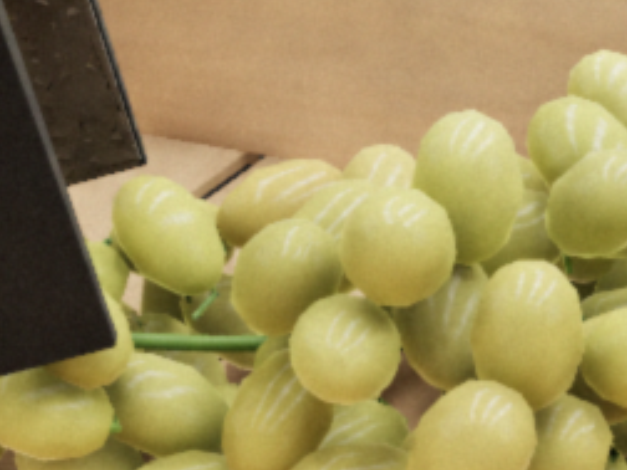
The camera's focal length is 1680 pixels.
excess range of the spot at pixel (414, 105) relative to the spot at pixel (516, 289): 20.0 cm
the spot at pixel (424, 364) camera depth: 27.1 cm
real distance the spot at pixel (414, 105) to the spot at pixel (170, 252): 15.2 cm
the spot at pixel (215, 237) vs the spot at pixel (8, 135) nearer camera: the spot at pixel (8, 135)
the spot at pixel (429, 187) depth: 26.4 cm
